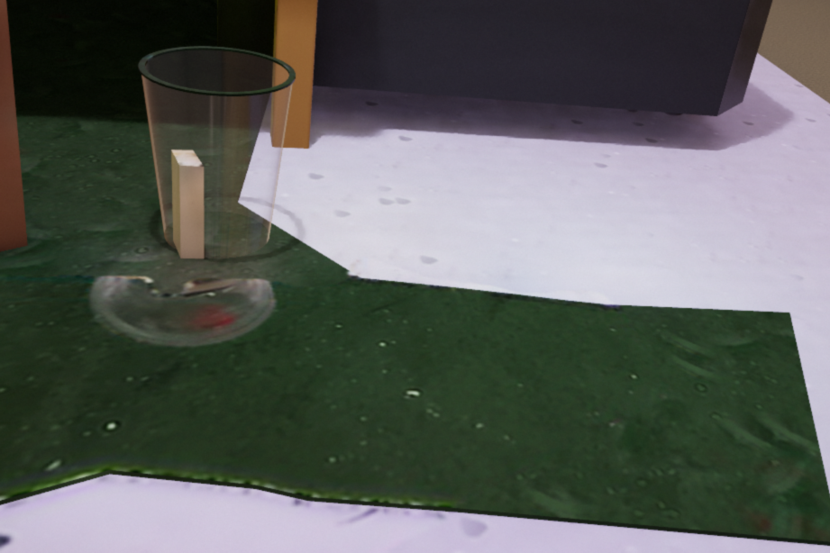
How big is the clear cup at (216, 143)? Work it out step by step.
True span ≈ 16.2 cm
Endpoints: (216, 46), (216, 258)
Apparent span = 258 − 46 = 212 px
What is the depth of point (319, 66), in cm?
90.2
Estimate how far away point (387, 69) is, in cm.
91.6
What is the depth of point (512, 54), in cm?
93.0
